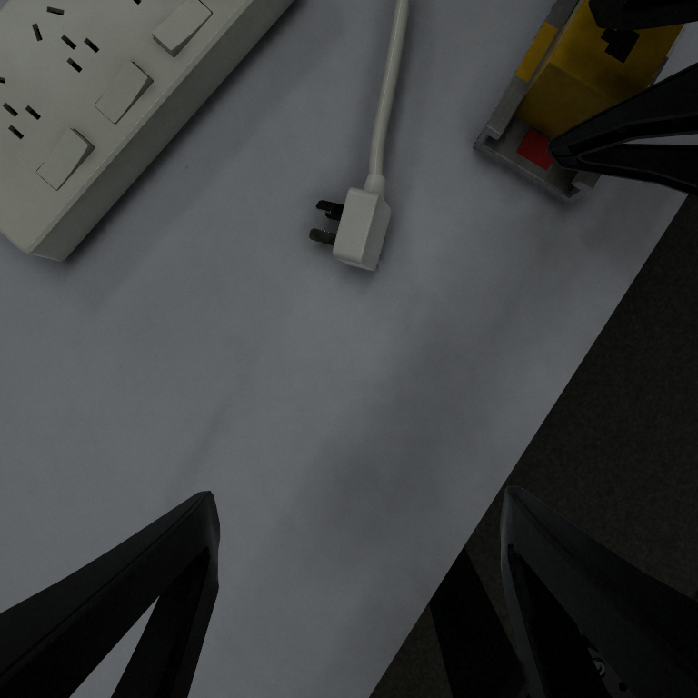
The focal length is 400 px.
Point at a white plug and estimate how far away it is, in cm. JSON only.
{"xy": [368, 220], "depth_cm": 19.2}
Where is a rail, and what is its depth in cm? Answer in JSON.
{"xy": [535, 165], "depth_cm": 22.1}
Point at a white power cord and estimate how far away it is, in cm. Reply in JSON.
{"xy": [383, 111], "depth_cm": 20.4}
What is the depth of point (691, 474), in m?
0.861
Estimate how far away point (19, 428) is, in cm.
23.4
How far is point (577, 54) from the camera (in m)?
0.176
